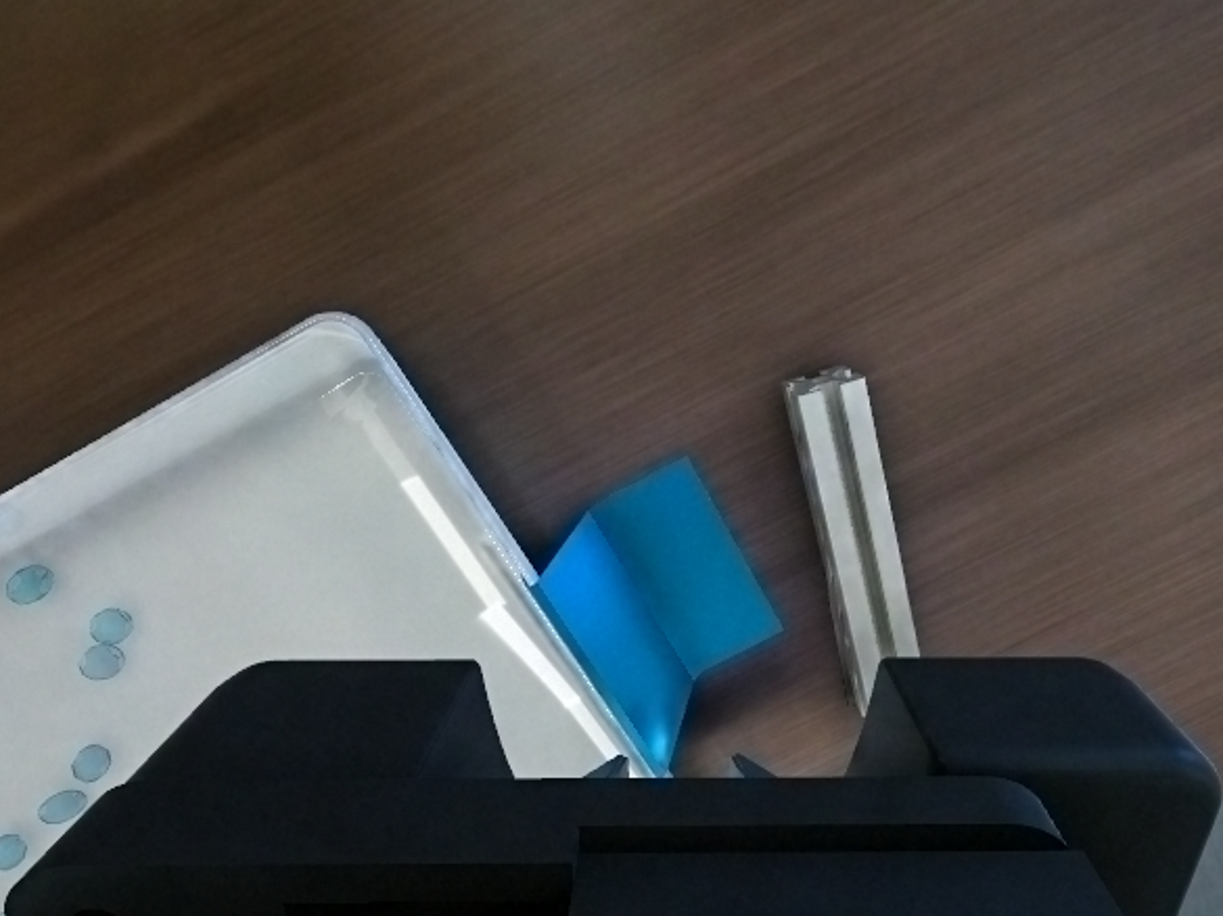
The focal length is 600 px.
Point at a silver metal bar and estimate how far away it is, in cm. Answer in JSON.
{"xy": [860, 517], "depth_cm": 18.0}
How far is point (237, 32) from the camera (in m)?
0.153
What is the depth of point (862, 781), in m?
0.037
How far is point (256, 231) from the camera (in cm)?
16.4
